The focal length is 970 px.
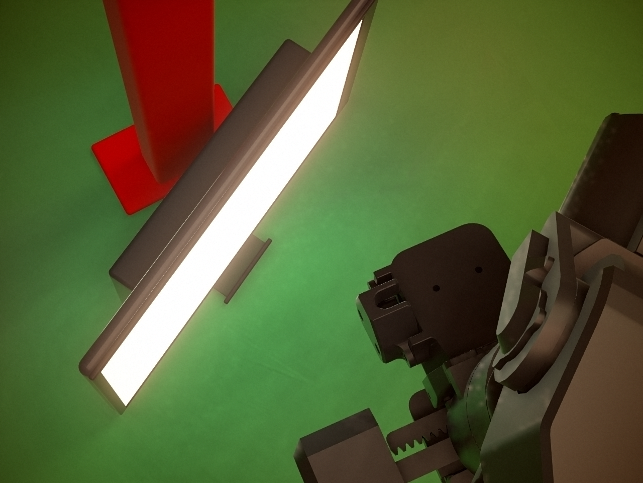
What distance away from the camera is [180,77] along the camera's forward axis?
19.42 inches

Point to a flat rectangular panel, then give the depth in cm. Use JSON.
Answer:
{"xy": [298, 101], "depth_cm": 53.1}

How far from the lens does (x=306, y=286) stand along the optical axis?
2.190ft

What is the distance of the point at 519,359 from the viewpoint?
0.257m

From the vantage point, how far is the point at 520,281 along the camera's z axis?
275 mm

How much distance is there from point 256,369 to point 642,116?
37.4 centimetres

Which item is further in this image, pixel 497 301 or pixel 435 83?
pixel 435 83

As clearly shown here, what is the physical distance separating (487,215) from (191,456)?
10.38 inches

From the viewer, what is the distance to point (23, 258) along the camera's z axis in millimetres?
650

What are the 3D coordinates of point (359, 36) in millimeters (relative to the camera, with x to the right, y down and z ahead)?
(23, -122, 579)

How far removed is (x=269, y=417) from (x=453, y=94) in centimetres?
26.6

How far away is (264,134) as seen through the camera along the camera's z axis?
20.62 inches

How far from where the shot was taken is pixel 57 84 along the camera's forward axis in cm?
67.6

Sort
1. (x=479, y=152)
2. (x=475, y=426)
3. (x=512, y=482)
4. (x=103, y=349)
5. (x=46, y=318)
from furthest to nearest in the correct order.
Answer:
(x=479, y=152) > (x=46, y=318) > (x=103, y=349) > (x=475, y=426) > (x=512, y=482)

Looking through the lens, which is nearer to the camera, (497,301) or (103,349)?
(497,301)

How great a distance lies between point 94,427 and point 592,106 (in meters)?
0.420

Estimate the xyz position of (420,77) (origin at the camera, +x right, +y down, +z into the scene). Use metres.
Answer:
(0.072, -0.119, 0.706)

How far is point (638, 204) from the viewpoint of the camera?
324 millimetres
